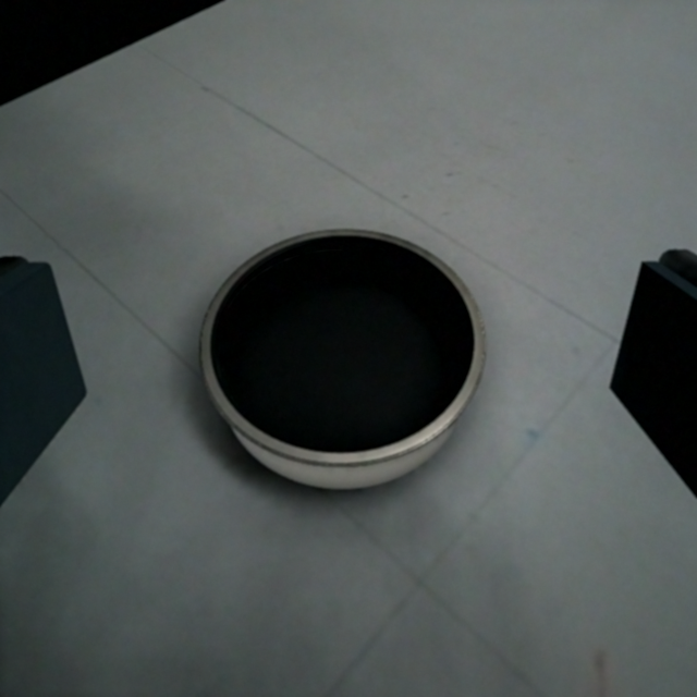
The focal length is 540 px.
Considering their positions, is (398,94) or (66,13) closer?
(398,94)

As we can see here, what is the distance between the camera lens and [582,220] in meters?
0.189

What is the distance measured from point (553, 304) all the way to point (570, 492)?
6.0cm

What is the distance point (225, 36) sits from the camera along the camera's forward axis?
26.1 centimetres

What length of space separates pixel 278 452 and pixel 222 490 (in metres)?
0.027

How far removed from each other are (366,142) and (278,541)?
156 mm

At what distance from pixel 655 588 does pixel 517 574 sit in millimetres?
31

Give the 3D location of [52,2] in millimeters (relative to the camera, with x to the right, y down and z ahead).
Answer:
(-446, -522, 814)

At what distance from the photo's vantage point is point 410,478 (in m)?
0.139

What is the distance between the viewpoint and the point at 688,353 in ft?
0.204

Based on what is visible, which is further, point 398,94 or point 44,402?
point 398,94

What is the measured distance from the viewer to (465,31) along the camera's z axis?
260mm

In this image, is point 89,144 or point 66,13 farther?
point 66,13

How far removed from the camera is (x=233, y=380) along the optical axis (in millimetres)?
150

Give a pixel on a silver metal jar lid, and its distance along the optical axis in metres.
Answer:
[334,317], 0.161 metres

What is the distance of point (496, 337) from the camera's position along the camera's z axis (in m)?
0.162

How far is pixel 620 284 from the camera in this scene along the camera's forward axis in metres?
0.173

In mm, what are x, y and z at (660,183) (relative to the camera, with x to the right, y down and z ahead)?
(115, -61, 198)
